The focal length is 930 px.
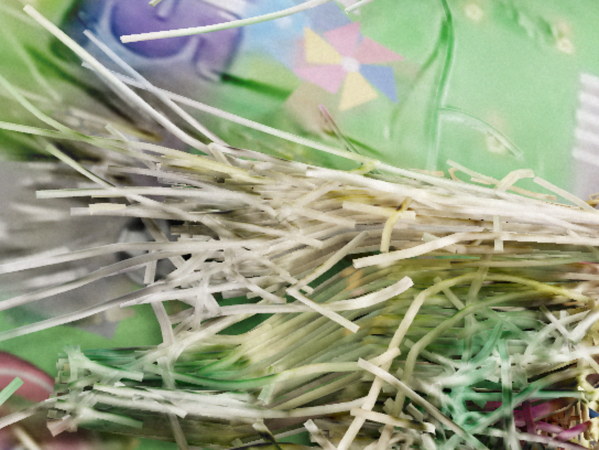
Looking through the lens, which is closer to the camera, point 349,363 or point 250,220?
point 349,363

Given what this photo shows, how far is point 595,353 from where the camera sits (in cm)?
38.4

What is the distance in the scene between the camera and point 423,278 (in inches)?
16.03

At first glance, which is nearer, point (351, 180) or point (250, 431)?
point (250, 431)

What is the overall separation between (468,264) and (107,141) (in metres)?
0.161

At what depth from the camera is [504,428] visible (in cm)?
36.6

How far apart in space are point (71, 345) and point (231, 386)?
0.063 m

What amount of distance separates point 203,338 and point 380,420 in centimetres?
7.9

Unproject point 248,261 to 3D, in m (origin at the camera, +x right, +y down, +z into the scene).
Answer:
(-0.022, 0.016, 0.393)

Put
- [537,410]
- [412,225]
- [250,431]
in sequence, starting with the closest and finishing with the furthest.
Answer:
[250,431]
[537,410]
[412,225]

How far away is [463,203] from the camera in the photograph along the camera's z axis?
39.0 centimetres

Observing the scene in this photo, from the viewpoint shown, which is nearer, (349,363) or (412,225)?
(349,363)

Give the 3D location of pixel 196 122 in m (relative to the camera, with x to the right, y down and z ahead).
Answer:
(-0.046, -0.046, 0.417)

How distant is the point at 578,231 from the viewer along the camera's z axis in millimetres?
397

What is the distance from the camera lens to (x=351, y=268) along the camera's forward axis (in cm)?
40.6

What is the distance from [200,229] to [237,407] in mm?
80

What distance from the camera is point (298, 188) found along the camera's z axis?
0.415 meters

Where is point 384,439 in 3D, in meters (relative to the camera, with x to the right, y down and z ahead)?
(0.031, 0.078, 0.342)

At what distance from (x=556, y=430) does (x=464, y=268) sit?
0.079 meters

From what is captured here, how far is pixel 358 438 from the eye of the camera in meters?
0.363

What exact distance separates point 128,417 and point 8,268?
0.257ft

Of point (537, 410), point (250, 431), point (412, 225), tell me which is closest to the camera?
point (250, 431)

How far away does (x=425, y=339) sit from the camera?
0.374 m
